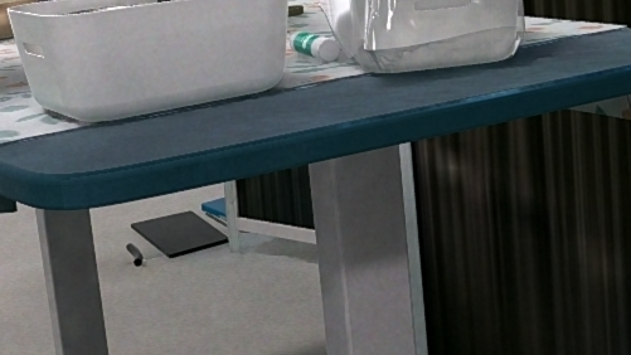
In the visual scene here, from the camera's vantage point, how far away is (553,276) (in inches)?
82.82

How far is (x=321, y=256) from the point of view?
1.277 metres

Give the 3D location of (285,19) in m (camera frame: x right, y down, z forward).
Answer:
(-0.028, -0.146, 1.174)

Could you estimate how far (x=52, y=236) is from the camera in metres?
2.151

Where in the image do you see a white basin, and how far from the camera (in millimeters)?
[147,54], 1102 millimeters

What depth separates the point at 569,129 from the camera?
6.617ft

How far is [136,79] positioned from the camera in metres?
1.102

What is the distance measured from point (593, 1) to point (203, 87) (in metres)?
0.977

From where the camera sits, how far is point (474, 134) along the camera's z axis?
2.123 meters

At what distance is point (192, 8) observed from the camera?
3.661 feet

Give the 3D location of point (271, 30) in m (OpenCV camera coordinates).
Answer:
(-0.040, -0.134, 1.159)

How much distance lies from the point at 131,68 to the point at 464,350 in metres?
1.287

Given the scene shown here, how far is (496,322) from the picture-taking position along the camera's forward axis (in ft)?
7.191
